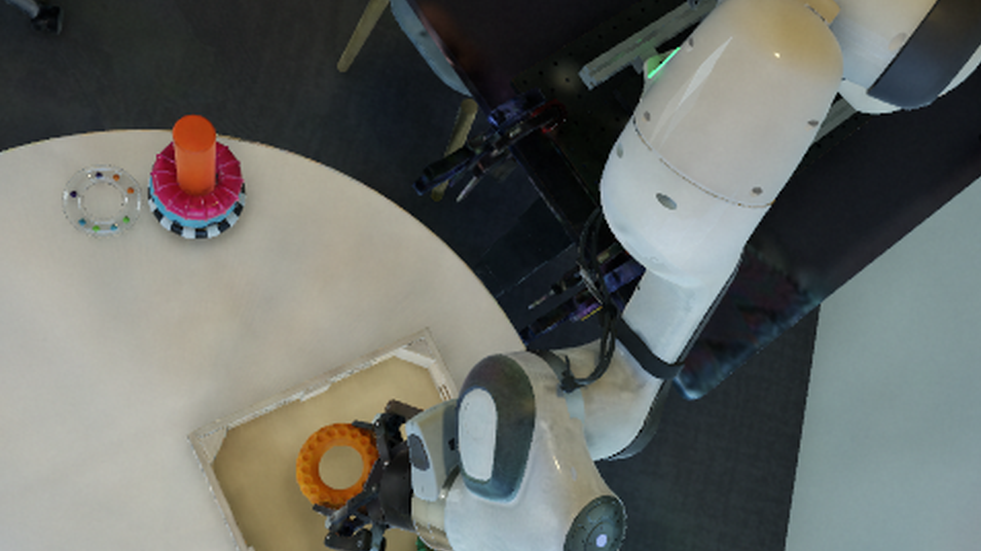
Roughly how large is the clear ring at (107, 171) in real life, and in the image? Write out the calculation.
Real size ≈ 8.3 cm
Edges: (102, 164), (102, 238)
Apparent size = 238 - 164 = 74 px
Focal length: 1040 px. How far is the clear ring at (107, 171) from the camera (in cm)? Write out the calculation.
Distance = focal length * real size / apparent size = 1040 * 8.3 / 74 = 116.6 cm
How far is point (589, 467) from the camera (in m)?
0.786
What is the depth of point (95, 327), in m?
1.130
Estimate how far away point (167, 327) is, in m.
1.150
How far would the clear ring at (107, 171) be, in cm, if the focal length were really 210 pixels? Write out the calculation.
Distance = focal length * real size / apparent size = 210 * 8.3 / 74 = 23.6 cm
